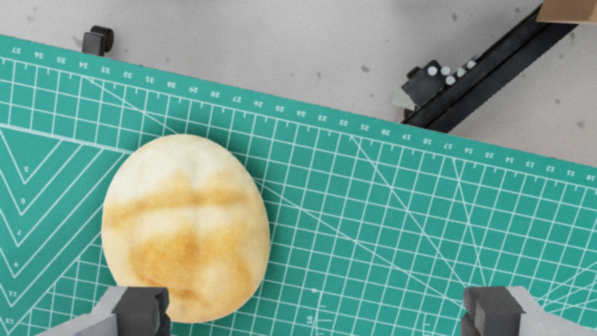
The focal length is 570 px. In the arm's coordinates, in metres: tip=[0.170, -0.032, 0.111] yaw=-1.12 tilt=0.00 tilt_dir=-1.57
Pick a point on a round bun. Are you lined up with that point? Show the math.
Round bun: pixel (176, 243)
Spot straight below the gripper: (308, 183)
Offset right in the image ≈ -0.053 m
Offset up in the image ≈ -0.011 m
Image right, in the arm's axes = (cos(yaw), sin(yaw)) = (cos(-1.12), sin(-1.12)) = (0.436, -0.900)
Image up, in the arm's axes = (-sin(yaw), cos(yaw)) = (0.900, 0.436)
Move = offset right * image right + offset up * image up = -0.053 * (0.436, -0.900) + (-0.011) * (0.900, 0.436) = (-0.033, 0.043) m
New position = tip + move = (0.170, -0.032) + (-0.033, 0.043) = (0.137, 0.011) m
Length of the move = sqrt((-0.033)^2 + 0.043^2) = 0.054 m
Lined up (within 0.02 m)? 0.054 >= 0.02, so no
